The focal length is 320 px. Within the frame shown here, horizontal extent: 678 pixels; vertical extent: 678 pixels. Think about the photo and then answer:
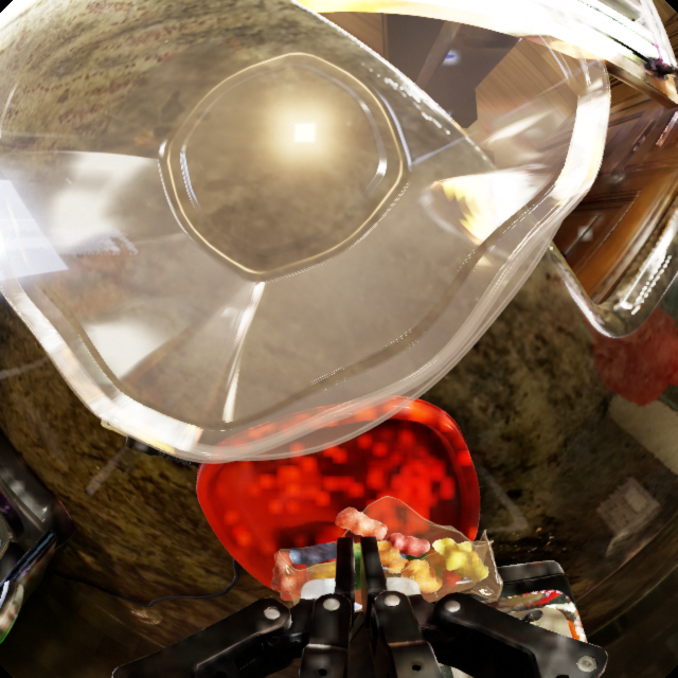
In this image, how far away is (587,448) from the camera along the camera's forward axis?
0.163 meters

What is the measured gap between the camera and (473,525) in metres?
0.163

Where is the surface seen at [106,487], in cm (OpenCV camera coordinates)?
(-17.3, 11.1, 18.0)

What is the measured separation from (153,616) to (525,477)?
1.401 feet

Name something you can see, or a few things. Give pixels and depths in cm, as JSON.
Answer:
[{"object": "pale pink gummy candy", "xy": [363, 525], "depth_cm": 15.2}, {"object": "black power cable", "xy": [234, 582], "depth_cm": 19.5}, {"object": "red gummy candy", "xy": [413, 543], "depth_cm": 15.8}]

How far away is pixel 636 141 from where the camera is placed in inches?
10.82

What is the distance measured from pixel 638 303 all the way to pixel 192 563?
14.59 inches

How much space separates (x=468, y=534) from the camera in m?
0.166

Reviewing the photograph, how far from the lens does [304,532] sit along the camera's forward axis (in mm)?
164

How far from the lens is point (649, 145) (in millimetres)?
236

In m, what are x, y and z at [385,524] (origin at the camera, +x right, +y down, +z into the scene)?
(0.025, 0.102, 0.157)

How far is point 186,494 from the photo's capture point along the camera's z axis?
17.5 cm

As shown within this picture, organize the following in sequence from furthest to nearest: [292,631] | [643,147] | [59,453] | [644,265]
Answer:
[643,147]
[59,453]
[644,265]
[292,631]

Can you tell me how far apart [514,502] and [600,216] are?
315mm

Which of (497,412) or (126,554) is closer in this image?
(497,412)

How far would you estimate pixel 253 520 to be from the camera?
0.551 feet

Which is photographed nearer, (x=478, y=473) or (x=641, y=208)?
(x=478, y=473)

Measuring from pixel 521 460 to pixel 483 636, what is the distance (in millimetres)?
127
